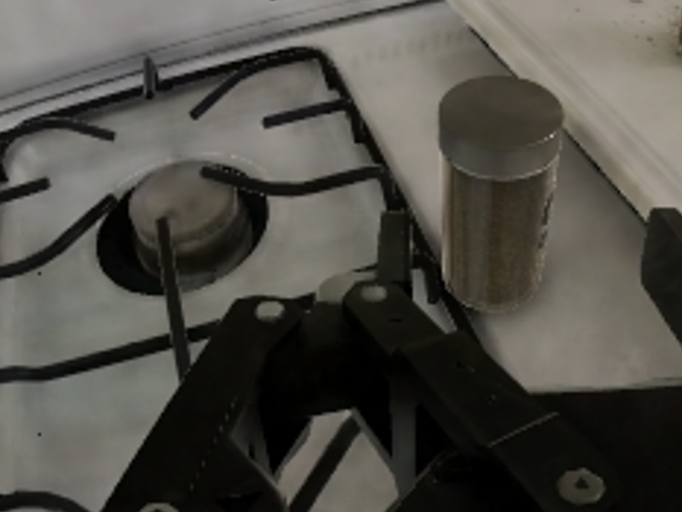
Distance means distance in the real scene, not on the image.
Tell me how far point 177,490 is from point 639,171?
24.7cm

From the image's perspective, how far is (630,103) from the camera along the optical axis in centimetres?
29.6

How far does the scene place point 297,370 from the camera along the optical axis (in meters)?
0.12

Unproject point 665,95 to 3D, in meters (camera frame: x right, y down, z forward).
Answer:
(0.160, -0.078, 0.298)

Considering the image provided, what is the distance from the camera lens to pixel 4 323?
0.33 metres

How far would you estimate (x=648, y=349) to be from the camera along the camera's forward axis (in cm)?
25.3

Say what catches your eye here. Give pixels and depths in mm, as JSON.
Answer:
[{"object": "seasoning jar", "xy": [487, 209], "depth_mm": 231}]

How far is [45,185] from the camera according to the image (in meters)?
0.33

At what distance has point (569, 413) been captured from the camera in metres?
0.09

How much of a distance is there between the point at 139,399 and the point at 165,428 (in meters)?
0.22

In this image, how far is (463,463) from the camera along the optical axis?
85mm

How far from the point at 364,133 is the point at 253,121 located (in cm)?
9.7

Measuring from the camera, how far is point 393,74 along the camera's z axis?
40.5cm

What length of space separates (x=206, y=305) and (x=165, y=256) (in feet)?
0.18

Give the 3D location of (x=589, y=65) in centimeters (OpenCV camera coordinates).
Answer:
(12.8, -9.8, 32.1)
